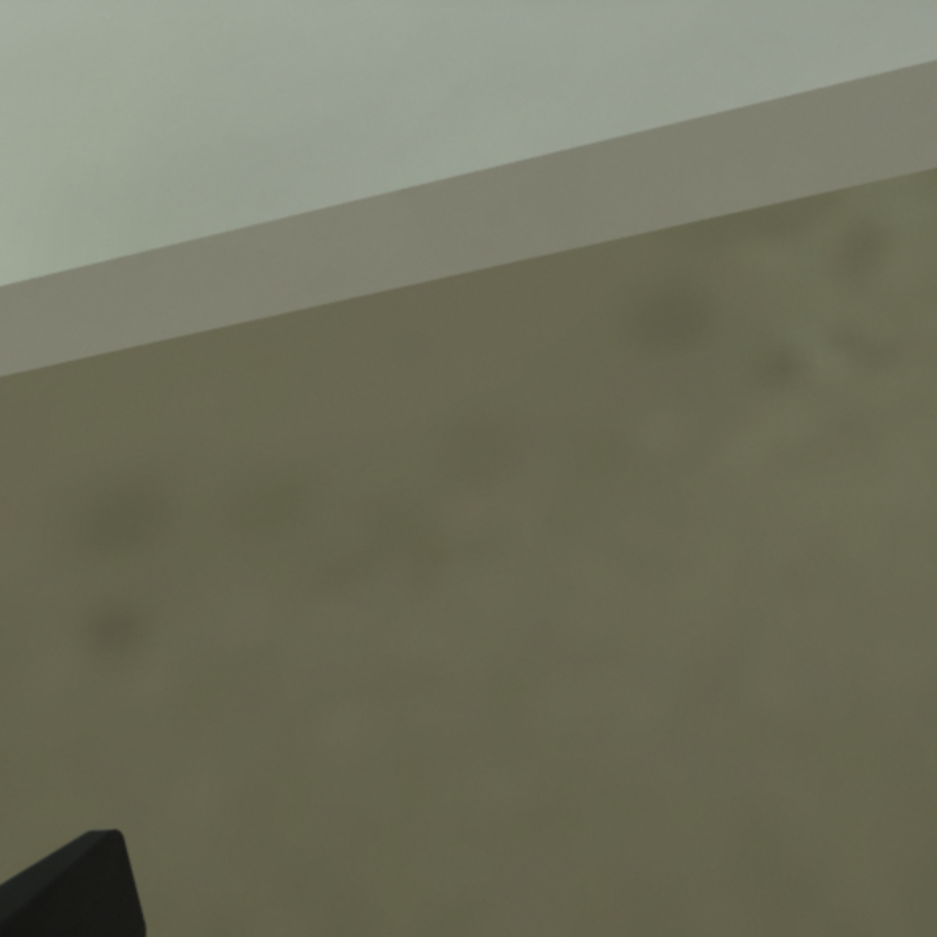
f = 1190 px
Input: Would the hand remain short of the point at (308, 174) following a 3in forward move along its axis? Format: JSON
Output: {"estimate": true}
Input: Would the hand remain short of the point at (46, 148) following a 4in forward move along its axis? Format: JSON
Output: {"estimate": true}
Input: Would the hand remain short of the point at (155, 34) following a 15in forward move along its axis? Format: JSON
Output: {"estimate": false}
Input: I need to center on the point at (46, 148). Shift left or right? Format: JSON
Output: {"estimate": "left"}
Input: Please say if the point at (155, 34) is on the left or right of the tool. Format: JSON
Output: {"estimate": "left"}
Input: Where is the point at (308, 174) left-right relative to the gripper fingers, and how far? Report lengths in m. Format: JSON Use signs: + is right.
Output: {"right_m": -0.057}
